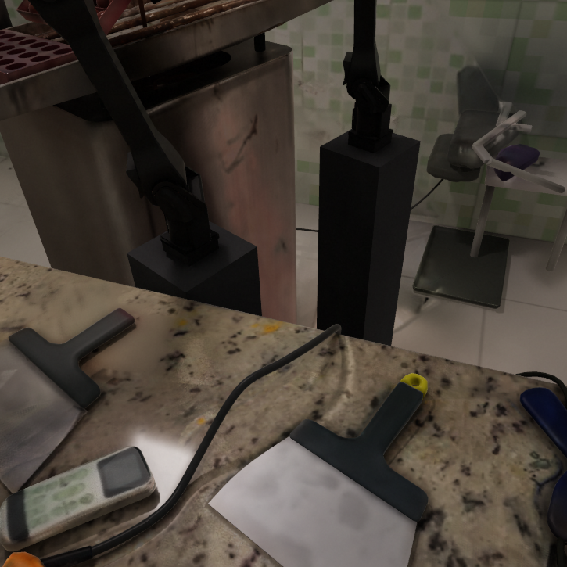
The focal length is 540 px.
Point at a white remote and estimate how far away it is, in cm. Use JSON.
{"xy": [64, 504], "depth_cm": 48.4}
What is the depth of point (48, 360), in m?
0.631
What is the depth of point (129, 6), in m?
1.209
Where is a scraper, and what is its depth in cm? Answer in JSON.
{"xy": [21, 420], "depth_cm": 57.5}
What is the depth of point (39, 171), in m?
1.190
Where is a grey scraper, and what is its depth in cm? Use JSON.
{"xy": [310, 508], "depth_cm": 48.4}
